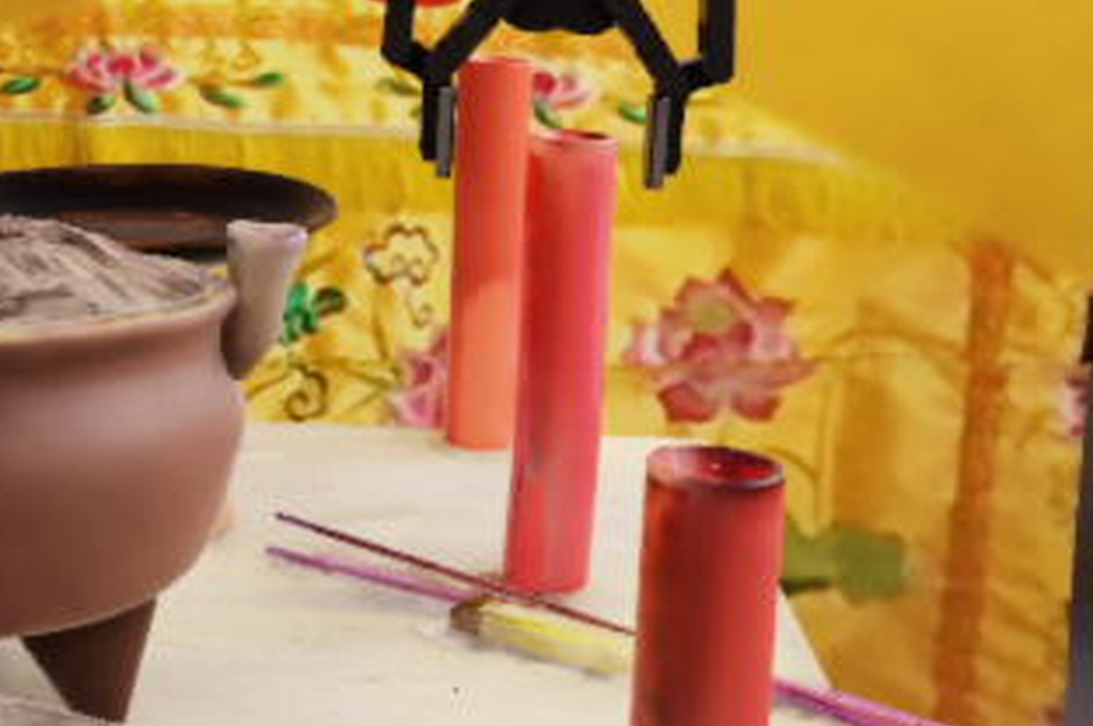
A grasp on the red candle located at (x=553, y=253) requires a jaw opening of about 4 centimetres.
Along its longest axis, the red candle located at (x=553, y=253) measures 19 centimetres.
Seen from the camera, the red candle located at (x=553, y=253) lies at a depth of 78 centimetres.
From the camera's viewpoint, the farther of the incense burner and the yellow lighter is the yellow lighter.
